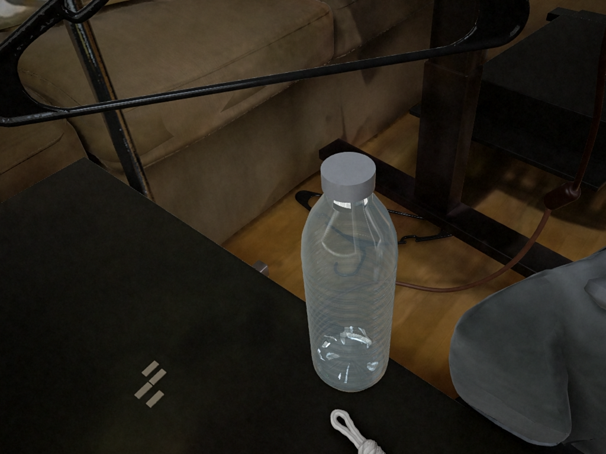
Tell me if the clear bottle at <357, 251> is nearer to the camera than 4 inches. Return a boolean.
false
how far behind the surface at <334, 184>, depth-wise, is the black hanger at <504, 21>? A rough figure will do. Spell it out.
four inches
How far away does the surface at <447, 200> sit from the point where this was shot? A rough figure will do. Spell it out.
thirty-nine inches
Depth to the white cord at <358, 438>, please. A rough figure will do. Spell it out.
fourteen inches
What's the camera depth reading for the surface at <96, 405>? A rough figure will do. Spell it out.
sixteen inches
Of the surface at <240, 33> and the surface at <181, 391>, which has the smaller depth?
the surface at <181, 391>
What's the camera-distance offset of the surface at <598, 242> beyond the surface at <120, 188>? A rough figure will do. Spell it out.
nineteen inches
In three-dimensional space, how far apart are the black hanger at <504, 21> and the clear bottle at <357, 251>? A rough figure will do. Spell it out.
nine inches
